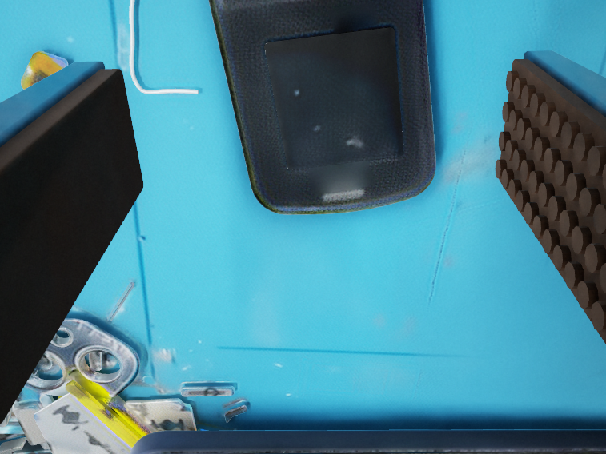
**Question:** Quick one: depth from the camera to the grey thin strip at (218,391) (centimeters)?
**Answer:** Approx. 19.0 centimeters

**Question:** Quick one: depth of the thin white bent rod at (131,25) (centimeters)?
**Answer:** Approx. 13.7 centimeters

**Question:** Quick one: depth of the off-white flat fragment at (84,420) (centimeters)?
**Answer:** Approx. 18.8 centimeters

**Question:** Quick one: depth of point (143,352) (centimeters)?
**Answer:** Approx. 18.6 centimeters

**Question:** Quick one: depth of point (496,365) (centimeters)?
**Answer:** Approx. 18.6 centimeters

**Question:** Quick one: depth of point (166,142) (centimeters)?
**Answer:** Approx. 15.3 centimeters

